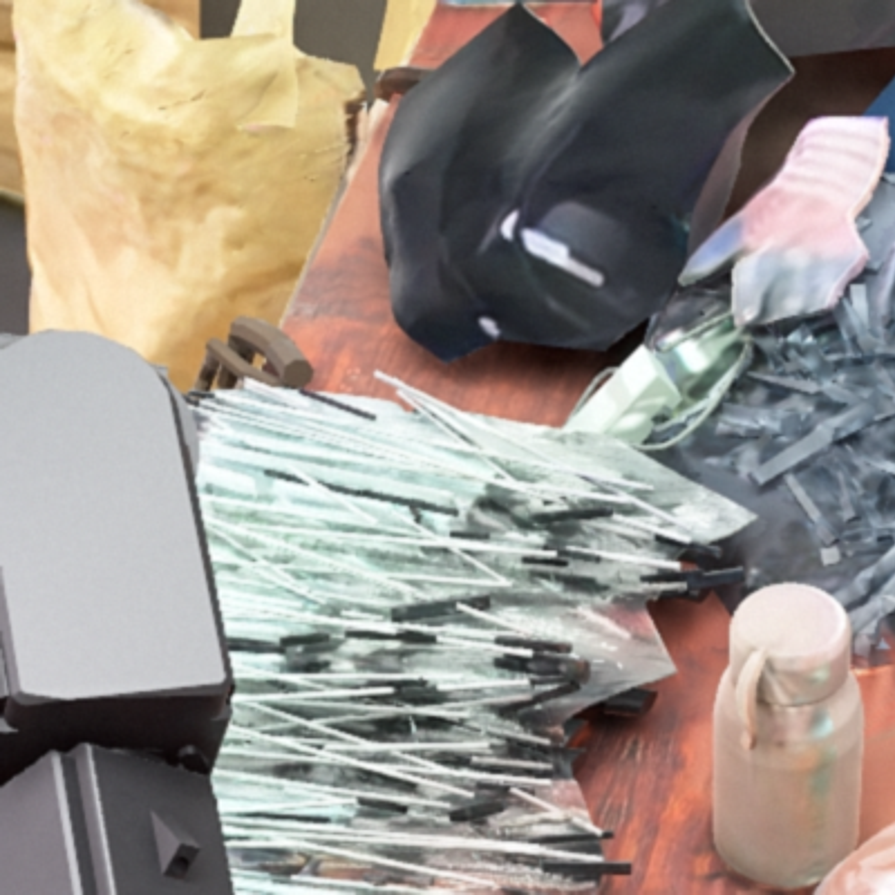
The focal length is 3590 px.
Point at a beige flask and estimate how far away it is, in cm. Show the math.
Pixel: (784, 806)
Opposite edges: (714, 736), (863, 736)
Apparent size = 863 - 714 = 149 px
Real size ~ 6.9 cm
Depth = focal length * real size / apparent size = 3590 * 6.9 / 149 = 166.2 cm
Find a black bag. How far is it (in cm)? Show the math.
Pixel: (486, 157)
Opposite edges: (378, 182), (733, 182)
Apparent size = 733 - 378 = 355 px
Real size ~ 20.0 cm
Depth = focal length * real size / apparent size = 3590 * 20.0 / 355 = 202.3 cm
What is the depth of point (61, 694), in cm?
127.3
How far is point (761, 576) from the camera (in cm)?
184.9
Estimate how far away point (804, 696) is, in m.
1.636
